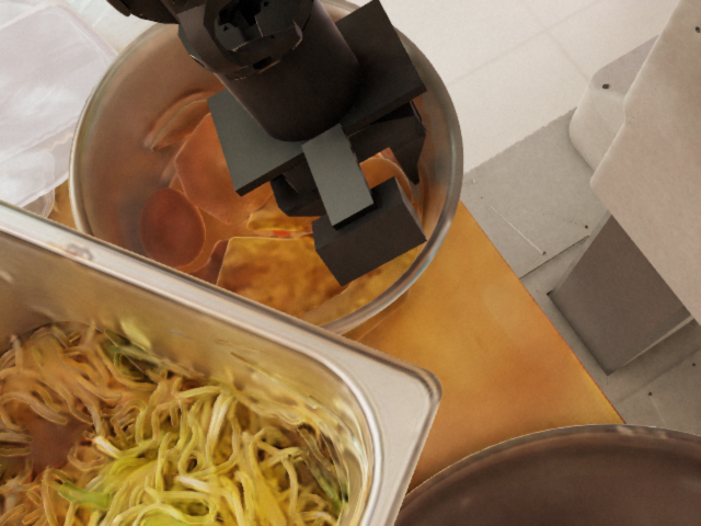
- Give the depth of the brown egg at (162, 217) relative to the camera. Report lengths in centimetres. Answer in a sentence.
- Its depth is about 47.8 centimeters.
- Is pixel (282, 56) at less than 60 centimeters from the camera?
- Yes.
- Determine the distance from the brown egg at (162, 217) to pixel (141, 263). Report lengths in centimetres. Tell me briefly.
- About 12.9 centimeters, straight-line.
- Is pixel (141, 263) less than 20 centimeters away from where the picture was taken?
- No.
